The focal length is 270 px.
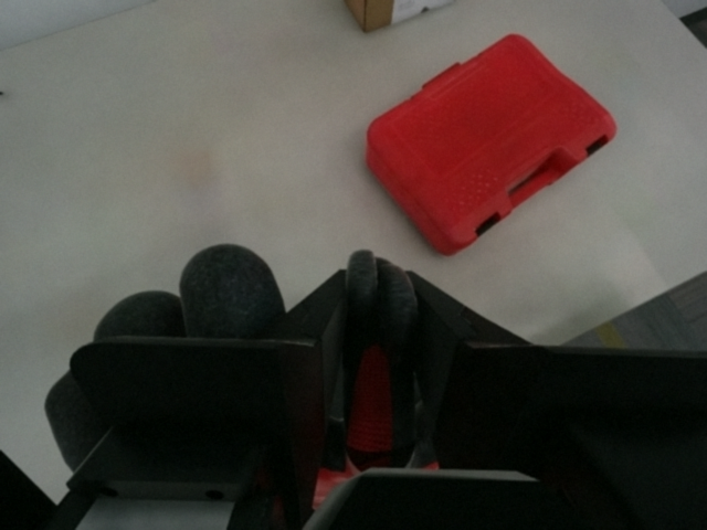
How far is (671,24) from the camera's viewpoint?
465 millimetres

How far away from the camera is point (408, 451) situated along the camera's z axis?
85mm

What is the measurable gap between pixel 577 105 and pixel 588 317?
0.28 metres

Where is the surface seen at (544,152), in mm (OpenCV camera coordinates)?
(238, -140, 331)

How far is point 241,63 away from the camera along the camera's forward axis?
44.6cm

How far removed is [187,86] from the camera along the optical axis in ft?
1.43

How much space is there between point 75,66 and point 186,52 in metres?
0.18

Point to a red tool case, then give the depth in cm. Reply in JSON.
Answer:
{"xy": [500, 105], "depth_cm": 34.7}

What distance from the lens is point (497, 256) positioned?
0.37m

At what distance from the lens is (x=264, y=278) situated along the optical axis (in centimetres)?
6.6

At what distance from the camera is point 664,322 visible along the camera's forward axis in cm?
108.2

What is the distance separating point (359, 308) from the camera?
8.1 cm

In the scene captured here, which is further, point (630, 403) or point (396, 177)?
point (396, 177)

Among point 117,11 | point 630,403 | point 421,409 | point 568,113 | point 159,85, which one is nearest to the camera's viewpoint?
point 630,403

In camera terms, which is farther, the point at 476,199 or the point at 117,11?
the point at 117,11

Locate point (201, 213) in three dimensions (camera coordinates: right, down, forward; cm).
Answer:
(-22.1, -7.5, 38.6)

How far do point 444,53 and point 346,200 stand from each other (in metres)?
0.32

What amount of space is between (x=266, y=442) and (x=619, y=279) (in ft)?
1.64
